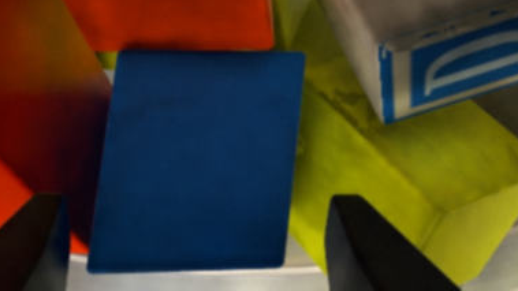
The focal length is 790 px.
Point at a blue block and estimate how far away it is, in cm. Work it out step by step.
Pixel: (205, 212)
Edges: (185, 271), (207, 50)
Size in pixels = sqrt((207 - 185)^2 + (271 - 50)^2) = 222 px
True size: about 3.3 cm
Distance from the camera = focal length * true size / size in pixels = 790 * 3.3 / 222 = 11.7 cm
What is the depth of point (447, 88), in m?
0.118
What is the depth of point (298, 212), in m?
0.140
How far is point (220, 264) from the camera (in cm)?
11.4
